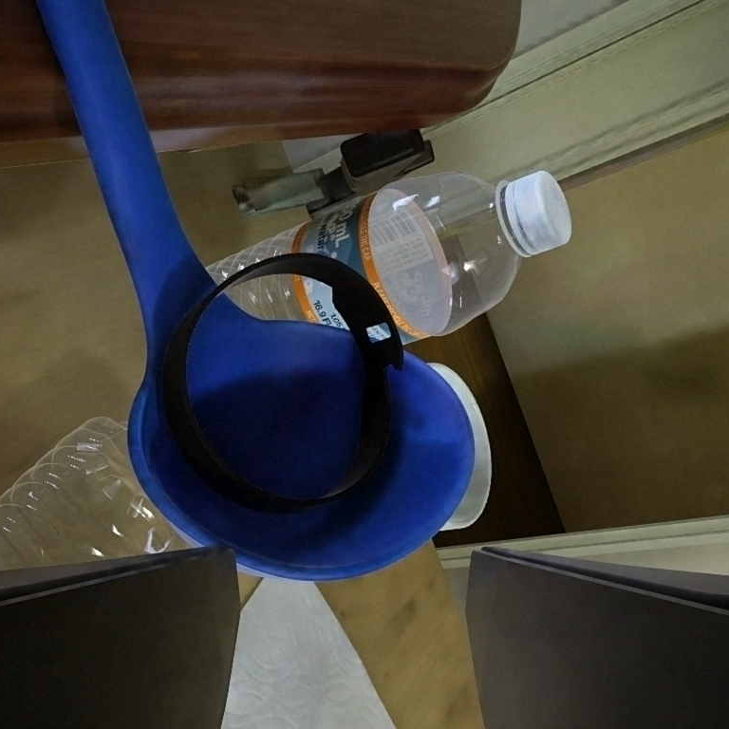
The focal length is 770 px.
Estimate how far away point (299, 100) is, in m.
0.262
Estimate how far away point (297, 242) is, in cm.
31.7
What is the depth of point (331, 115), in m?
0.282
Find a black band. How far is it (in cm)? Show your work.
Location: (351, 296)
Edges: (252, 510), (306, 252)
Size in the image = sqrt((306 - 252)^2 + (510 - 252)^2) = 264 px
Actual size ≈ 6.3 cm
Distance = focal length * actual size / size in the image = 770 * 6.3 / 264 = 18.4 cm
